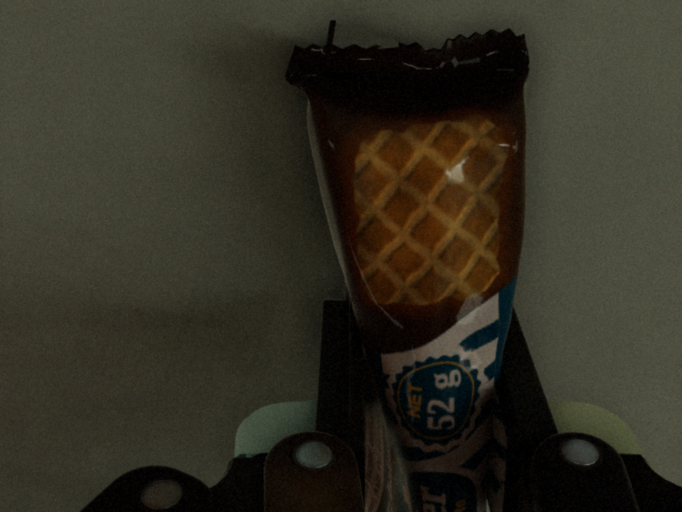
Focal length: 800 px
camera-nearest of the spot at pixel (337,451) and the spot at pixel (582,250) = The spot at pixel (337,451)
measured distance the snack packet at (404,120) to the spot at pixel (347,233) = 1.7 centimeters
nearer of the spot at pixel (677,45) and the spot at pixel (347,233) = The spot at pixel (347,233)
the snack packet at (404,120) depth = 11.0 centimeters
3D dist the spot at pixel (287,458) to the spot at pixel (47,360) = 8.3 centimeters
